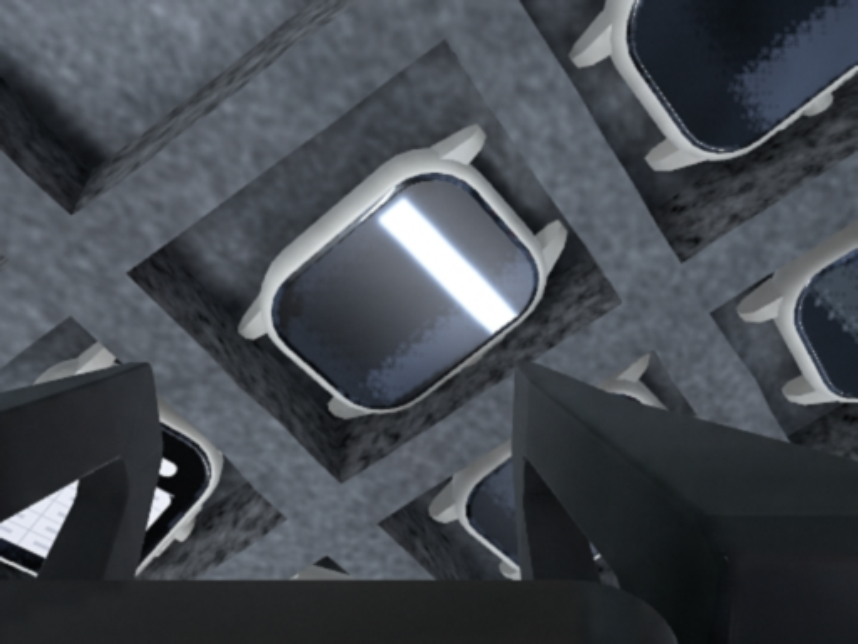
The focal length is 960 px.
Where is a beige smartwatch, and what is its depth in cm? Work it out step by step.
Pixel: (329, 306)
Edges: (304, 370), (503, 199)
Size in the image = √((503 - 304)² + (370 - 199)²) = 262 px
Physical size ≈ 4.7 cm
Distance = focal length × physical size / size in the image = 960 × 4.7 / 262 = 17.2 cm
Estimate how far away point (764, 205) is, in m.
0.163
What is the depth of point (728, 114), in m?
0.161
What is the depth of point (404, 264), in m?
0.166
